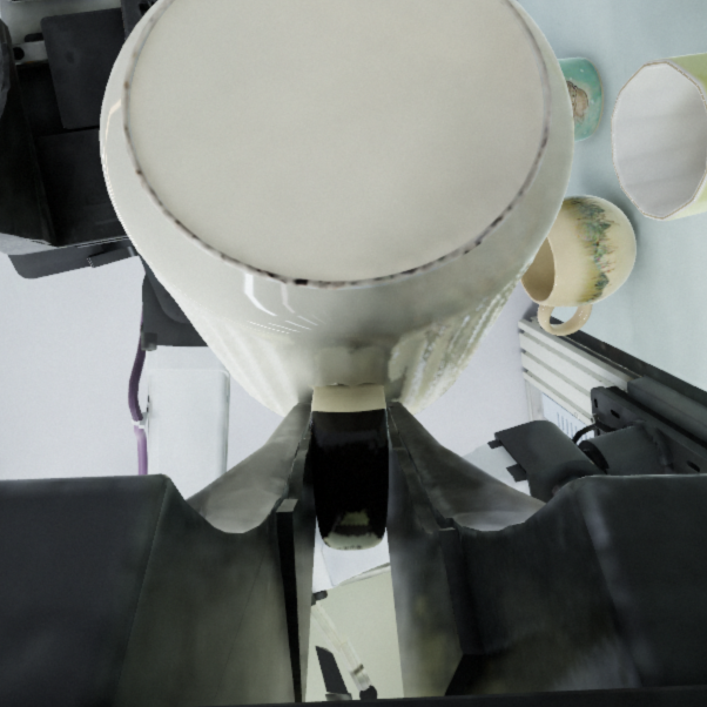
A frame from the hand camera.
Input: whats closer to the camera the beige round mug seen at (x=573, y=271) or the white ribbed mug seen at (x=357, y=103)
Output: the white ribbed mug
Input: Estimate how far from the lens point (x=157, y=334) is. Give it in centimetres.
Output: roughly 37.9 centimetres
Input: Of point (x=604, y=194) and point (x=405, y=26), which has the smaller depth?
Output: point (x=405, y=26)
Input: Of point (x=150, y=358) and point (x=394, y=69), is the latter farther from the camera?
Output: no
Input: Point (x=260, y=619) — depth in centimetres?
Output: roughly 6.8 centimetres
Input: is the camera less than 5 centimetres away from point (x=281, y=11)
Output: no
Input: Between the white ribbed mug seen at (x=357, y=103) and the beige round mug seen at (x=573, y=271), what's the distance in centimetres?
Output: roughly 44.7 centimetres
